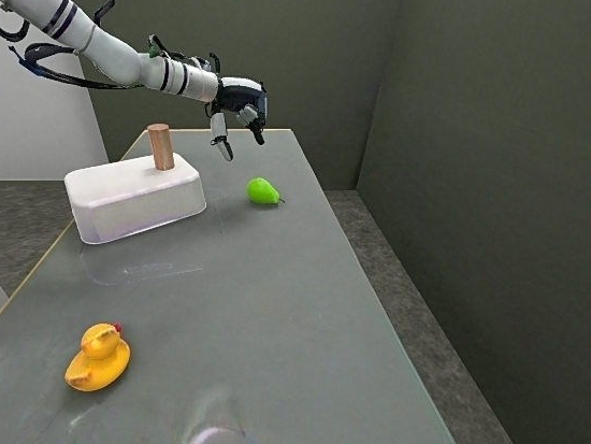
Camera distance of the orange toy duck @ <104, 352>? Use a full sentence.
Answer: The distance from the camera to the orange toy duck @ <104, 352> is 356 mm.
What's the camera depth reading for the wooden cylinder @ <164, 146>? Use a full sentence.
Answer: The range from the camera to the wooden cylinder @ <164, 146> is 649 mm.
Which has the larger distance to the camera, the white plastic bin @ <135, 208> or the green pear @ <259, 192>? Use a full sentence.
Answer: Of the white plastic bin @ <135, 208> and the green pear @ <259, 192>, the one sitting further away is the green pear.
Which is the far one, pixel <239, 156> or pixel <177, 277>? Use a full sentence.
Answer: Comparing pixel <239, 156> with pixel <177, 277>, the object at greater depth is pixel <239, 156>.
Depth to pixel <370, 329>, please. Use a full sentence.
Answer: The estimated depth of pixel <370, 329> from the camera is 482 mm.
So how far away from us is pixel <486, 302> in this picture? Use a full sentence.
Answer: Relative to the camera, pixel <486, 302> sits at a depth of 1170 mm.
